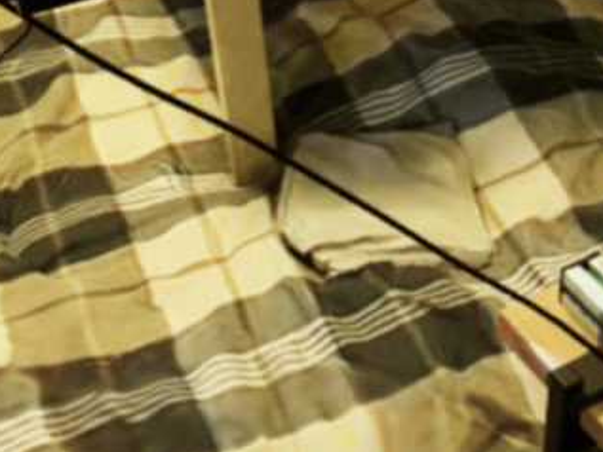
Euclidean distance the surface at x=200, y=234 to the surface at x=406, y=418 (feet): 1
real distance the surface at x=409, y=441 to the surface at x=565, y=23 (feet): 2
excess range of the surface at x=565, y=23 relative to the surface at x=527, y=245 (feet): 1
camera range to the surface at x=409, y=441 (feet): 4
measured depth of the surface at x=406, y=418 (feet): 4
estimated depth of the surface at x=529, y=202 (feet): 5
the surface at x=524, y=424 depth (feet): 4
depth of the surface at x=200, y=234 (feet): 5
